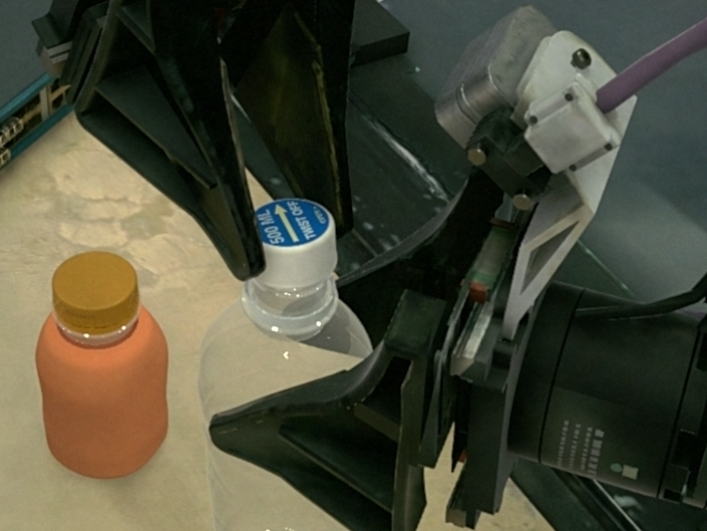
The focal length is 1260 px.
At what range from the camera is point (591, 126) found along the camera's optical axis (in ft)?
1.019

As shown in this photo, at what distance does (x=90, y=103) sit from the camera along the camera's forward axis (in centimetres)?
39.6

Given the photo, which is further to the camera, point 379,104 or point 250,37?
point 379,104

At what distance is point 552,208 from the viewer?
13.86 inches

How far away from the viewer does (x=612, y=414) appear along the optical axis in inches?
14.69

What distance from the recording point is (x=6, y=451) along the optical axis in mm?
645

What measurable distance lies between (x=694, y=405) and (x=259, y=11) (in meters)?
0.179

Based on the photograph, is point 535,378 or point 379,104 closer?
point 535,378

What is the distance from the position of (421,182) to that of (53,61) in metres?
0.461

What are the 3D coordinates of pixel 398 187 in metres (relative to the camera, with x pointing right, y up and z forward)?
(0.029, 0.051, 0.822)

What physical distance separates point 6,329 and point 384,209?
0.816 feet

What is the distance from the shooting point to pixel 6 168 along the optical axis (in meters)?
0.803

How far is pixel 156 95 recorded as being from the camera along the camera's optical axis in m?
0.387

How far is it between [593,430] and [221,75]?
15.1cm

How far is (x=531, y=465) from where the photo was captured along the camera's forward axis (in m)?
0.689

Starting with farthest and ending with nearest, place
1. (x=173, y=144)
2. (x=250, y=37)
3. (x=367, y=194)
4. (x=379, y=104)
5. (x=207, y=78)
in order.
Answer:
(x=379, y=104)
(x=367, y=194)
(x=250, y=37)
(x=173, y=144)
(x=207, y=78)

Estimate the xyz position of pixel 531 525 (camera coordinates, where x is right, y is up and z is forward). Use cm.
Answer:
(8.9, -13.1, 64.3)
